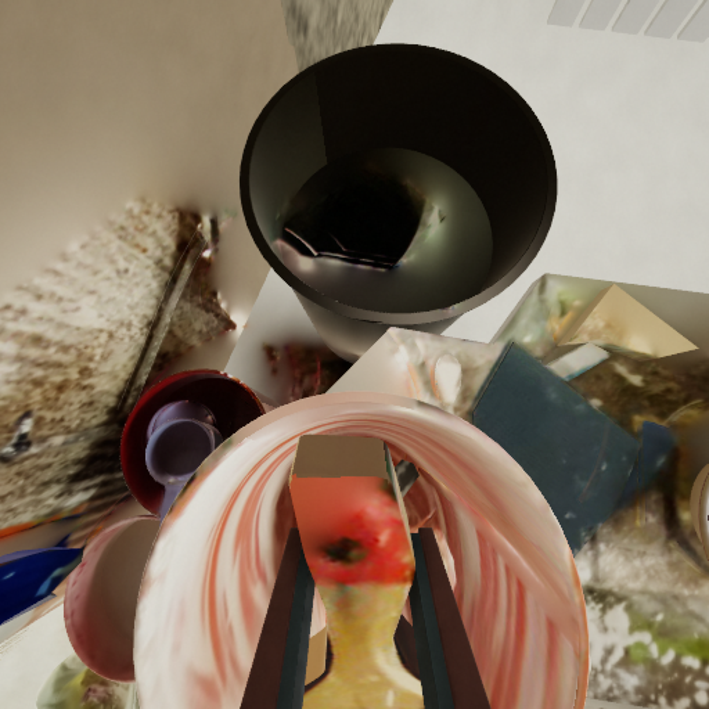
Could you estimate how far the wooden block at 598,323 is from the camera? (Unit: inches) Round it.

14 in

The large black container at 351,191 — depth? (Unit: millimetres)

727 mm

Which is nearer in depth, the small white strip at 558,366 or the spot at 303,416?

The spot at 303,416

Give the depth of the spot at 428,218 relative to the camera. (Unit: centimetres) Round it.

71 cm

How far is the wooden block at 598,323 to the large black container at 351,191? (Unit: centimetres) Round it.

57 cm

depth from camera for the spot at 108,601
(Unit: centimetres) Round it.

71 cm

